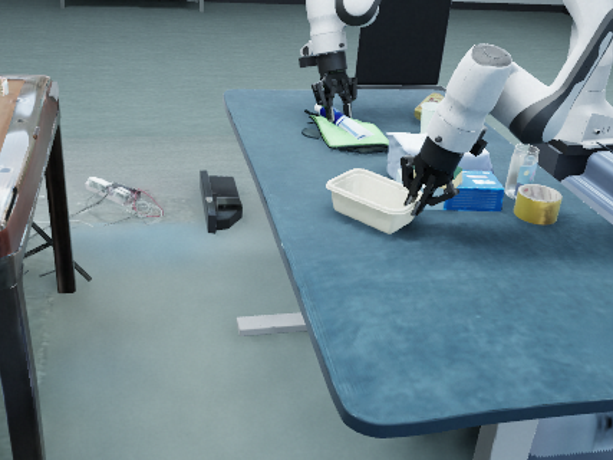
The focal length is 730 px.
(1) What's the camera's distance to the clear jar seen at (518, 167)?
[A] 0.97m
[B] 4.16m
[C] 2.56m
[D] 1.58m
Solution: D
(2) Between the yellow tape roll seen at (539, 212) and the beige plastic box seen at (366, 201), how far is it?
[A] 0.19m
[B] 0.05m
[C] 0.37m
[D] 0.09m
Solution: C
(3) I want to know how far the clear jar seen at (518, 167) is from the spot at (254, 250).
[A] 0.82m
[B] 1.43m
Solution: B
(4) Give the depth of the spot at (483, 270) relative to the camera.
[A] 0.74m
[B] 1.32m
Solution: B
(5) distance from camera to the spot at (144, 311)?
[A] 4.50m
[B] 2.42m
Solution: B
